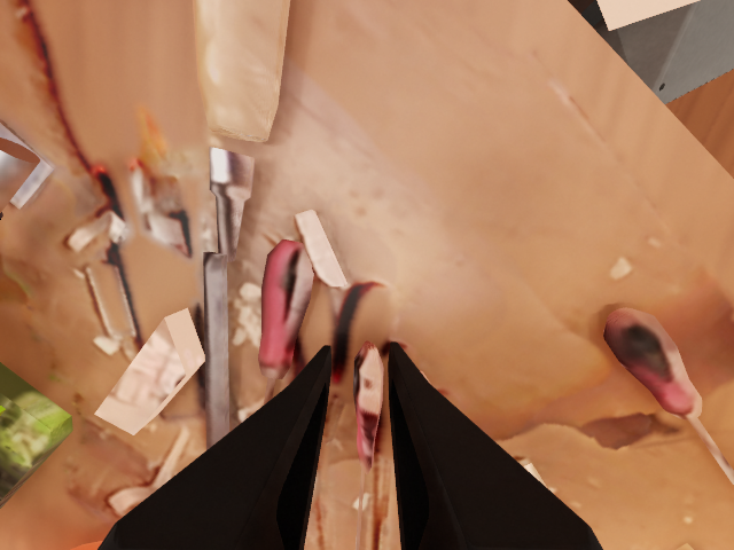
Looking at the wooden offcut at (155, 371) and the wooden handled chisel at (256, 62), the one further back is the wooden offcut.
Of the spot at pixel (326, 392) and the spot at pixel (668, 54), the one in front from the camera's view is the spot at pixel (326, 392).
A straight line from the wooden handled chisel at (256, 62) to the wooden offcut at (155, 371) would be 12cm long.
